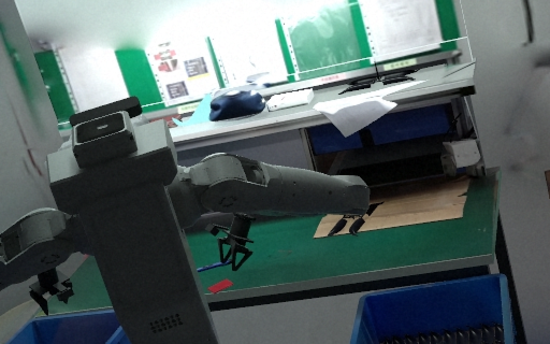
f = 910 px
Prompt: Does the blue parts bin near [452, 303] lie beyond 5 feet of the camera?
a: Yes
b: No
Response: a

Prompt: What's the camera's distance to the cardboard sheet near [390, 214]?
a: 41.5 feet
b: 85.4 feet
c: 20.1 feet
d: 9.8 feet
Response: d

Prompt: Depth estimate for the surface at [219, 116], please.
a: 14.0 feet
b: 9.9 feet
Response: b

Prompt: I need to know if the light blue pointed sheet near [202, 110] is closer than 7 feet to the camera.
a: Yes
b: No
Response: b

